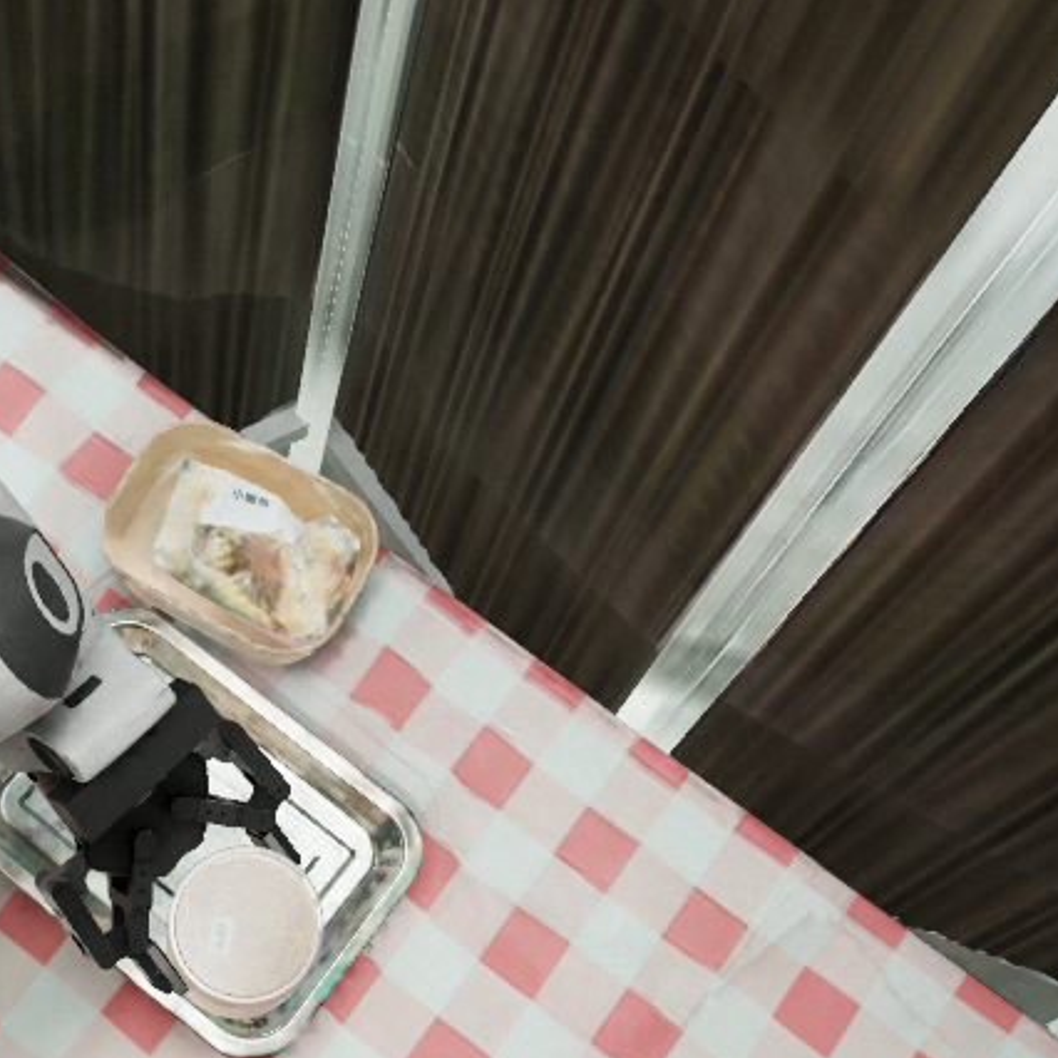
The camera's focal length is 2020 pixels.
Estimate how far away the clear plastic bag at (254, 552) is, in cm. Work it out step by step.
Real size ≈ 8.0 cm
Edges: (229, 613), (278, 496)
Size in the image = √((278 − 229)² + (613 − 496)²) = 127 px
Distance = focal length × real size ÷ size in the image = 2020 × 8.0 ÷ 127 = 127.2 cm
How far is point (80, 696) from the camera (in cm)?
101.2
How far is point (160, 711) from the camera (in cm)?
100.7
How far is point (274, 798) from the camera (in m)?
1.13
